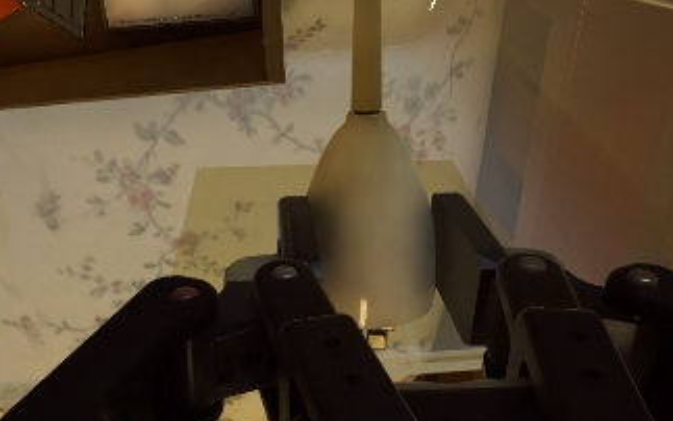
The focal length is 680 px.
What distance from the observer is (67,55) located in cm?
42.5

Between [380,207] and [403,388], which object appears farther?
[380,207]

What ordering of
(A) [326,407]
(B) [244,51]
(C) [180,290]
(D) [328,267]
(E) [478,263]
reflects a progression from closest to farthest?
(A) [326,407], (C) [180,290], (E) [478,263], (D) [328,267], (B) [244,51]

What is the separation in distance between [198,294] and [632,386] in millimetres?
68

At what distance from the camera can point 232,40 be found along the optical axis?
0.421 m

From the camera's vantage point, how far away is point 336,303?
0.534ft

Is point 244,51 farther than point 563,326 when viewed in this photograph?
Yes

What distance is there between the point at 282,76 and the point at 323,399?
0.938ft

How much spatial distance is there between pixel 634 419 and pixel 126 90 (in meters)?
0.319

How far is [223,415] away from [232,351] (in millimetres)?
526

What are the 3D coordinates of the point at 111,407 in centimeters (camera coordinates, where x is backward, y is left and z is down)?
(-9.2, 3.2, 2.8)

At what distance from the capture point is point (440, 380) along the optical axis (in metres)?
0.752

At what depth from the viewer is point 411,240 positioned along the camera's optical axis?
161 mm

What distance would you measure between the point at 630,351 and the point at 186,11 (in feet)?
1.130

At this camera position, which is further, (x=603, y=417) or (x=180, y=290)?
(x=180, y=290)

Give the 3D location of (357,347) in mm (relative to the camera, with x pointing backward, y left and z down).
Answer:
(-97, -3, 20)

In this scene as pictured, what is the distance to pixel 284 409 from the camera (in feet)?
0.351

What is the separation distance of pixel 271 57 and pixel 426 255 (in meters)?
0.212

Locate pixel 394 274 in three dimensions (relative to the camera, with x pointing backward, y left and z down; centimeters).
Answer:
(-16.0, -1.3, 1.5)

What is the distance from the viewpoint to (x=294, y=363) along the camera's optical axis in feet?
0.315

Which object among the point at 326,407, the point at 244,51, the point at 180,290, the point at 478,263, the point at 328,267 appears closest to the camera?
the point at 326,407

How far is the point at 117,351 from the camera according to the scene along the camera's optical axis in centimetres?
10.0

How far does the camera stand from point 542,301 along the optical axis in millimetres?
118
